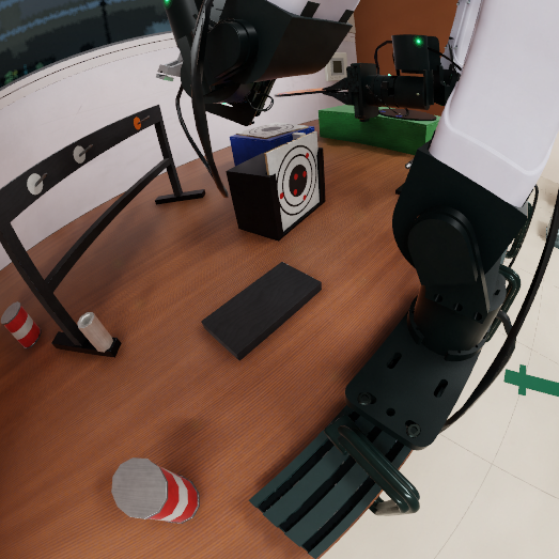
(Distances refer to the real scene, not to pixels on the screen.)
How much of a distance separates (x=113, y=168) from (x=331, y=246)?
0.616 m

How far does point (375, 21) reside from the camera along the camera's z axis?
81.1 centimetres

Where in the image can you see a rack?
(81, 342)

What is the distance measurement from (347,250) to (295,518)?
0.998ft

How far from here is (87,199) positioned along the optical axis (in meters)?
0.607

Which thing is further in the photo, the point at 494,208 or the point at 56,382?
the point at 56,382

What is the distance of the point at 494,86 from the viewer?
0.242 feet

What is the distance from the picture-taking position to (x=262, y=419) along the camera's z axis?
0.212 meters

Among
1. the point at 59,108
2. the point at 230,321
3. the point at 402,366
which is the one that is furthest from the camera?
the point at 59,108

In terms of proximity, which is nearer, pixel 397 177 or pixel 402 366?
pixel 402 366

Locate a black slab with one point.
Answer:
(251, 325)

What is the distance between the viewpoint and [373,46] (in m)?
0.909

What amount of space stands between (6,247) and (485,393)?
134.3 centimetres

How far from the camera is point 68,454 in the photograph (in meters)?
0.186

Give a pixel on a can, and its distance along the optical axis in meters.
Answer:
(148, 488), 0.128 meters

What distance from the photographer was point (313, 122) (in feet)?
3.287

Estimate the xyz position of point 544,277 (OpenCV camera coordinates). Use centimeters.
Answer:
(161.5, 0.1, 121.1)

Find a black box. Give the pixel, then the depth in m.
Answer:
(249, 208), 0.389 m

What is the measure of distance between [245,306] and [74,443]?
232mm

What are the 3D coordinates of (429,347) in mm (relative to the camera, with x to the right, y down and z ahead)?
(110, 51, 186)

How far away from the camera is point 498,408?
0.791 metres
